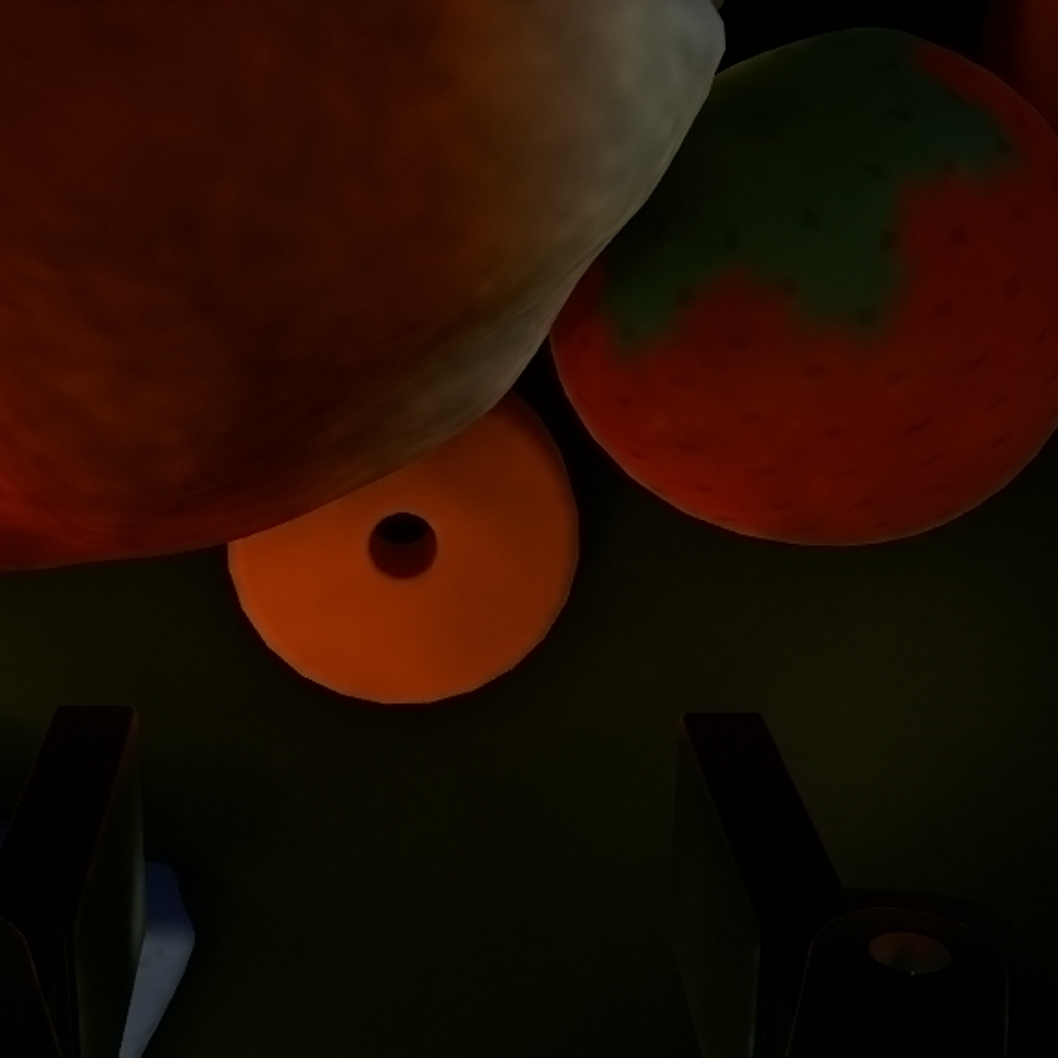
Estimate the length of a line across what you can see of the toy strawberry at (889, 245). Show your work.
Physical size ≈ 4.6 cm
Edge pixels: (707, 521), (1000, 79)
Apparent size = √((1000 - 707)² + (521 - 79)²) = 530 px
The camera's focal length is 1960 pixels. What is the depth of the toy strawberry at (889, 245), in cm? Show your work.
Distance from the camera = focal length × physical size / apparent size = 1960 × 4.6 / 530 = 17.0 cm
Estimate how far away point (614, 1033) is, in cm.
23.7
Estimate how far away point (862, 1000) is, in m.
0.12
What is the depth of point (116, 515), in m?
0.15
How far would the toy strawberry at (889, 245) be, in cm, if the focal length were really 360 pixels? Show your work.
Distance from the camera = focal length × physical size / apparent size = 360 × 4.6 / 530 = 3.1 cm
